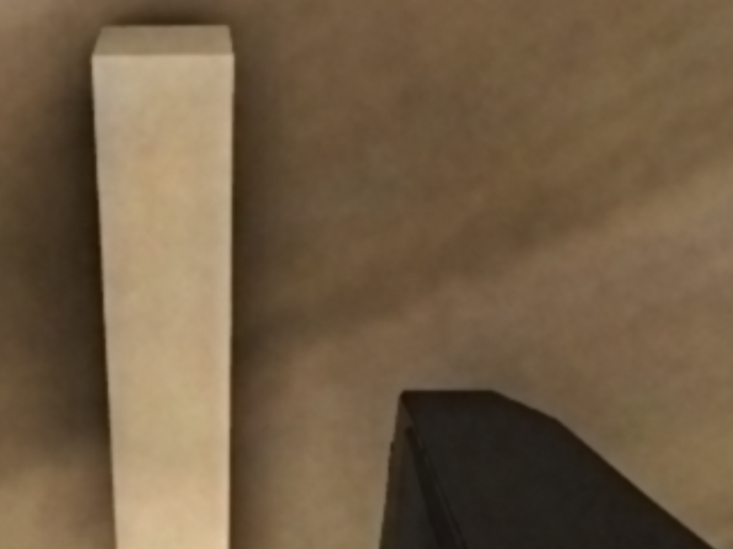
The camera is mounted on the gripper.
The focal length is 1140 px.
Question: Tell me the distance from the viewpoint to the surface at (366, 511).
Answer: Roughly 111 mm.

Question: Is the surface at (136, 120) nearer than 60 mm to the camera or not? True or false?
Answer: False.

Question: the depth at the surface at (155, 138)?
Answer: Roughly 83 mm.

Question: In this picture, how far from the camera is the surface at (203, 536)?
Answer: Roughly 97 mm.

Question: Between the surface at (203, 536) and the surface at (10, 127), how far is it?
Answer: Roughly 38 mm.

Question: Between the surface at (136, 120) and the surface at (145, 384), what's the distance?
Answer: Roughly 22 mm.

